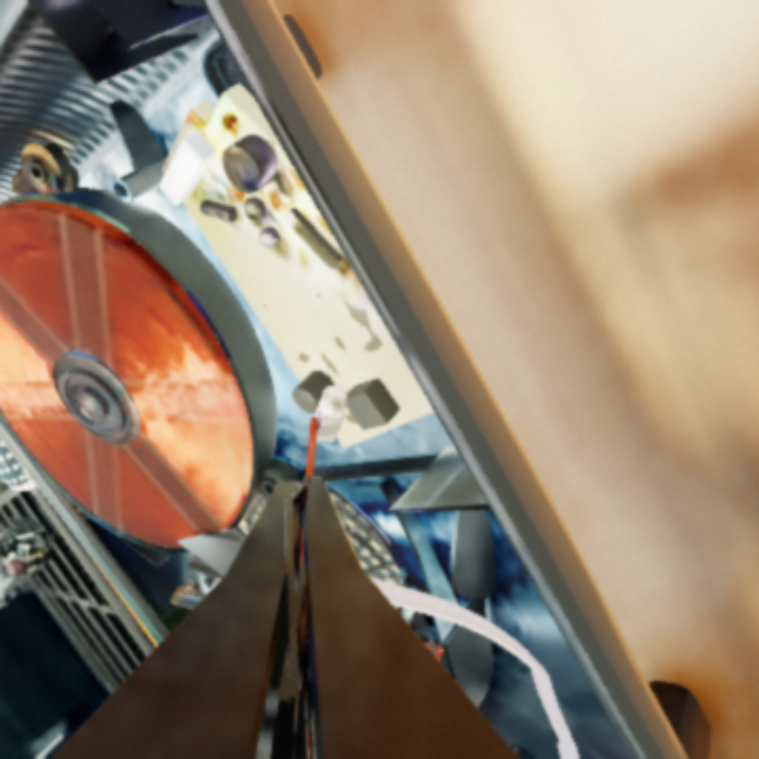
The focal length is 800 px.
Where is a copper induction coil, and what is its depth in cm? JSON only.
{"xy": [64, 334], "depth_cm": 28.3}
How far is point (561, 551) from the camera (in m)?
0.201
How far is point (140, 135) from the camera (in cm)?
24.3
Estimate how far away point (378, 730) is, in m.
0.074
